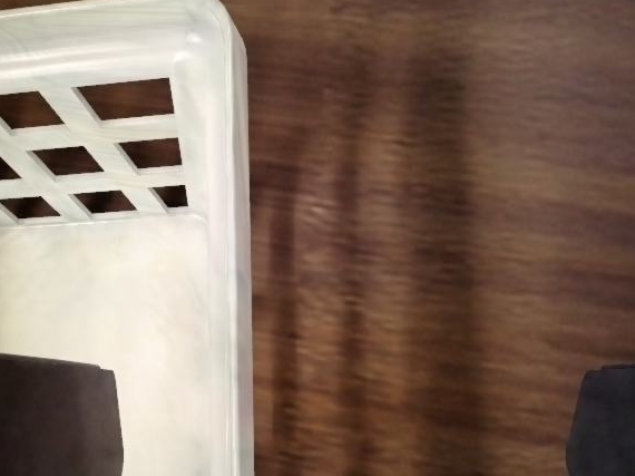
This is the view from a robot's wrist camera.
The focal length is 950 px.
Relative to my fingers, the spot at x=215, y=112 is on my left.
Straight-line range from the fingertips to the white basket @ x=69, y=284: 4.7 inches.
Relative to the gripper, the spot at x=604, y=69 is on the right.
The forward distance from the fingertips along the gripper's axis to the spot at x=215, y=112 is 2.5 inches.
